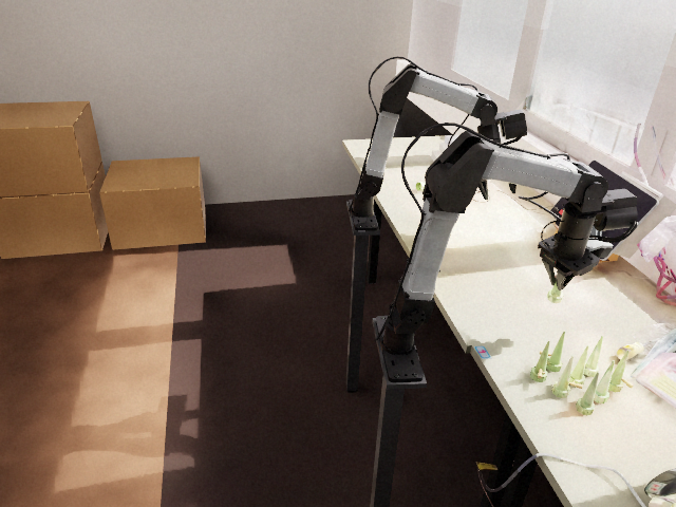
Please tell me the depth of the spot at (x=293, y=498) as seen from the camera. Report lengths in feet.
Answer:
5.3
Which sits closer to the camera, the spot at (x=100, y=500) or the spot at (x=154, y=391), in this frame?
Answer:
spot at (x=100, y=500)
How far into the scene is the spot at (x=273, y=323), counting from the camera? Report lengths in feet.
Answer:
7.7
